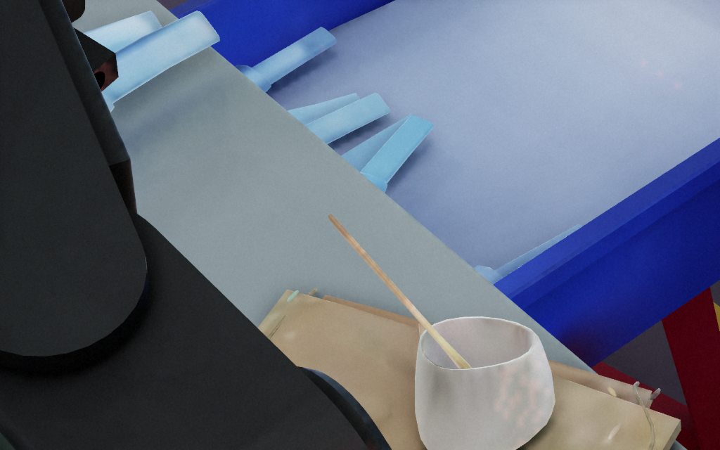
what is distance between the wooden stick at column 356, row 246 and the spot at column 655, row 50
28.1 inches or so.
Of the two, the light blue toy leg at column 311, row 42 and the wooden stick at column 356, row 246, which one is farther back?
the light blue toy leg
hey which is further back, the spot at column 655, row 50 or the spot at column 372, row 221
The spot at column 655, row 50 sits farther back.
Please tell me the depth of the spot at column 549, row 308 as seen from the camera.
That's 41.3 inches.
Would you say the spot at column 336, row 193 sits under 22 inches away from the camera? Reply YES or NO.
NO.
